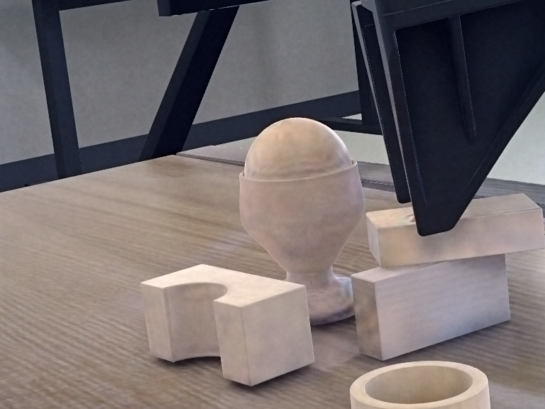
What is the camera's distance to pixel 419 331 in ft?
1.606

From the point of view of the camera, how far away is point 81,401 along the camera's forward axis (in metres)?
0.479

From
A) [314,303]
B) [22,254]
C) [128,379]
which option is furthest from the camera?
[22,254]

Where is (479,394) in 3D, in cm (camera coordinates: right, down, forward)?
(6.1, 5.6, 40.0)

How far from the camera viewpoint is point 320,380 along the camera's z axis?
0.472 metres

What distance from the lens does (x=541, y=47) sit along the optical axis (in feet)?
1.496

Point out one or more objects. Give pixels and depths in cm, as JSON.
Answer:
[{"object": "light wooden arch block", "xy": [184, 324], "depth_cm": 50.3}, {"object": "wooden flat block", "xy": [412, 307], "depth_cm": 48.7}, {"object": "wooden egg cup", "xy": [321, 231], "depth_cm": 52.2}]

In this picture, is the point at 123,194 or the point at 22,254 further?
the point at 123,194

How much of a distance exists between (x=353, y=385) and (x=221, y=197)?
0.391 metres

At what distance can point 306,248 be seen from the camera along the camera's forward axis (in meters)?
0.528

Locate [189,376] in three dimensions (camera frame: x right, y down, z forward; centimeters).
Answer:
(-3.0, 6.2, 49.2)

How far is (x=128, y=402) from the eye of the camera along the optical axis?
1.548 feet

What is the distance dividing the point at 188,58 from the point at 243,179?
45.2 centimetres

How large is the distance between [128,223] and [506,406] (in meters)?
0.367

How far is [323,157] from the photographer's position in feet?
1.714

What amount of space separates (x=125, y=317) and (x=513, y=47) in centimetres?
21.1

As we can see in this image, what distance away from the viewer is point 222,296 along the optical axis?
47.7 cm
